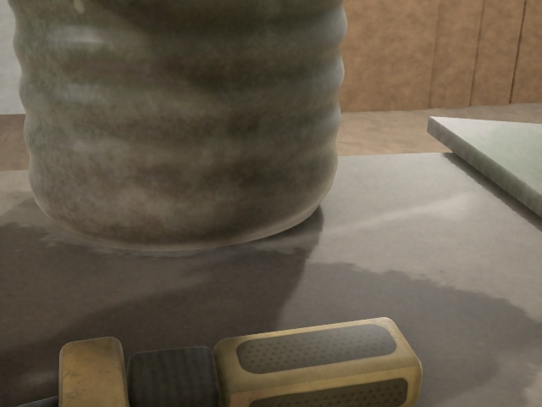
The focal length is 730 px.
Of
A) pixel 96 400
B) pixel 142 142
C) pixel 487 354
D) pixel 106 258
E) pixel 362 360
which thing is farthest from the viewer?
pixel 106 258

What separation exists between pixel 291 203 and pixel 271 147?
3.3 cm

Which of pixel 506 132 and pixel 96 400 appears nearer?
pixel 96 400

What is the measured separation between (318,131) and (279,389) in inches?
5.89

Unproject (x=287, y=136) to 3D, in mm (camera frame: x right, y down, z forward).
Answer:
(7, -29, 314)

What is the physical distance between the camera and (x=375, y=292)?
292 millimetres

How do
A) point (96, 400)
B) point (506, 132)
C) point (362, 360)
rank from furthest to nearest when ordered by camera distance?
point (506, 132) > point (362, 360) > point (96, 400)

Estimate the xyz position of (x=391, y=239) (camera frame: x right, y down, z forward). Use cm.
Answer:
(5.6, 1.7, 34.0)

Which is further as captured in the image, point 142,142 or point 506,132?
point 506,132

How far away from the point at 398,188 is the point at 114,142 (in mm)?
171

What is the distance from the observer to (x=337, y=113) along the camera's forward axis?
34.7 centimetres

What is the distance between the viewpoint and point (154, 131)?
0.29 metres

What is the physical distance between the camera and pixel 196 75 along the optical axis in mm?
283

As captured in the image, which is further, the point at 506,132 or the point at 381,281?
the point at 506,132

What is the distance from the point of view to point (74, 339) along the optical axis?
256mm

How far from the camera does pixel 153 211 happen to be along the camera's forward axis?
30.4 cm

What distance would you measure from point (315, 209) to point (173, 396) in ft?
0.59

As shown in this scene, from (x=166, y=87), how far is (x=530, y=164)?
226 mm

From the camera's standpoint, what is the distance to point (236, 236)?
32.4 centimetres

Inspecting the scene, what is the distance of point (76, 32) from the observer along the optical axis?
0.28m

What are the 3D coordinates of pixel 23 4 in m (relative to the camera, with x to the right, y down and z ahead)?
(-0.098, -0.079, 0.290)

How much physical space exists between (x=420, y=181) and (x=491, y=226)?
0.07m

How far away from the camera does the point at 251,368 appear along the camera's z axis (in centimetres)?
21.0
